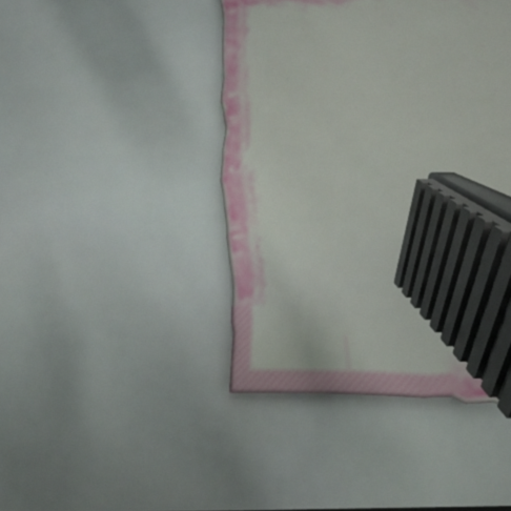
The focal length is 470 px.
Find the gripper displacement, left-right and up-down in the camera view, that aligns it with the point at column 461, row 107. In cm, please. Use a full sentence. Lining the jaws up with the point at column 461, row 107 requires a translation of 12.8 centimeters right and 0.5 centimeters up.
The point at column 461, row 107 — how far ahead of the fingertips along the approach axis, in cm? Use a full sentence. The gripper's remaining advance to be level with the point at column 461, row 107 is 13.6 centimeters.
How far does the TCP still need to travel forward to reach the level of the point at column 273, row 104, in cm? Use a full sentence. The fingertips would come level with the point at column 273, row 104 after a forward move of 14.3 centimeters.
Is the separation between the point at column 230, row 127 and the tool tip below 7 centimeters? no
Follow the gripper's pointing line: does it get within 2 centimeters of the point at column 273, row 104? no
